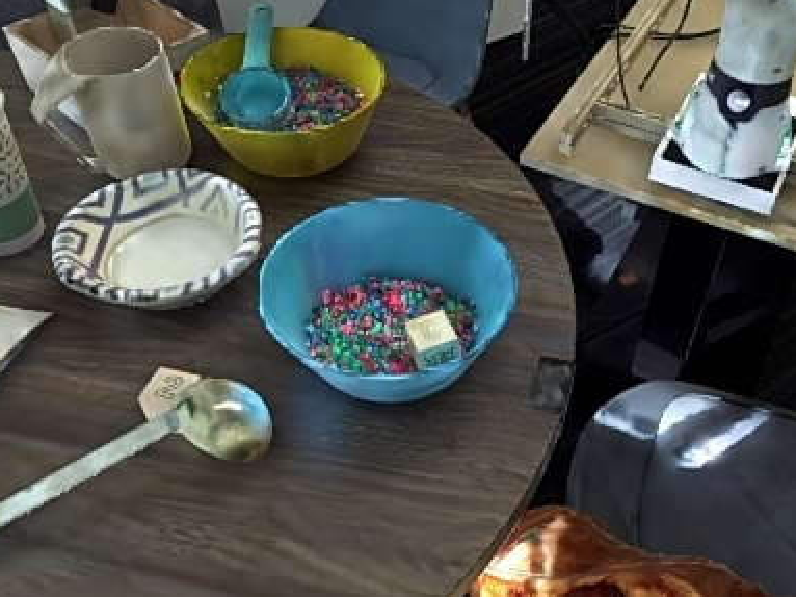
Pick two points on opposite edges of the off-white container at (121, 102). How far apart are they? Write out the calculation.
Actual size: about 10.6 cm
Edge pixels: (43, 125), (176, 87)
Size in the image = sqrt((176 - 43)^2 + (125 - 87)^2) = 138 px
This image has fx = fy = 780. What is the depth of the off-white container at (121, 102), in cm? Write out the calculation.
Distance = focal length * actual size / size in the image = 780 * 10.6 / 138 = 59.9 cm
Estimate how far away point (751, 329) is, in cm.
177.1
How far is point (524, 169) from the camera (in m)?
2.411
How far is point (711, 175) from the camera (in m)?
1.165
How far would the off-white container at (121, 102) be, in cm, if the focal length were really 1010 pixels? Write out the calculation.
Distance = focal length * actual size / size in the image = 1010 * 10.6 / 138 = 77.6 cm
